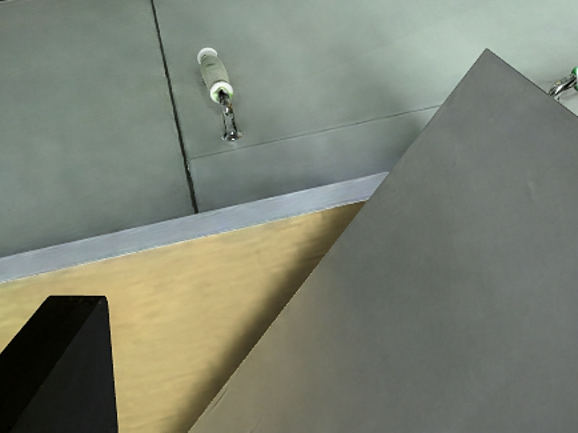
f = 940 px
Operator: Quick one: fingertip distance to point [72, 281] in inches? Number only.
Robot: 15.3
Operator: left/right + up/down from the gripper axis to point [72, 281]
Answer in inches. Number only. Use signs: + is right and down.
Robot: [-6.3, 5.1]
